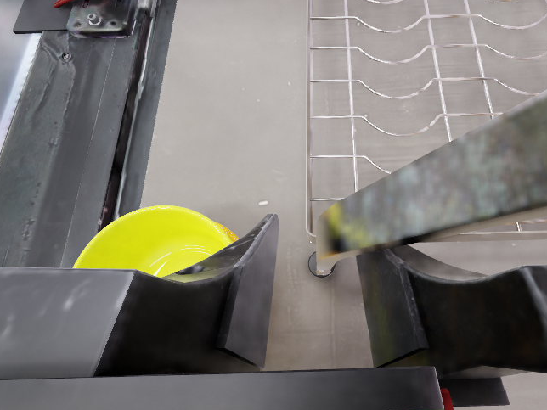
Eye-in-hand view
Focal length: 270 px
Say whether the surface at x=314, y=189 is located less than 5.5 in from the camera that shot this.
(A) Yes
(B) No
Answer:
B
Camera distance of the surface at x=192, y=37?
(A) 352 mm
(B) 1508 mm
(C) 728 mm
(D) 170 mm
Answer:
A
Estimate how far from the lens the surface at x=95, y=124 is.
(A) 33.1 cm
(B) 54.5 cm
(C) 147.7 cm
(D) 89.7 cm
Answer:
A
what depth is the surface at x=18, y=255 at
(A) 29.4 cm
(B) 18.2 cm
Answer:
A
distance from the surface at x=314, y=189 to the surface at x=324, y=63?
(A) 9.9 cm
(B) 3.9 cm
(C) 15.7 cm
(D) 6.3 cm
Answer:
C
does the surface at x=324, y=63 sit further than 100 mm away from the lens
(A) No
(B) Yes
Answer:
B
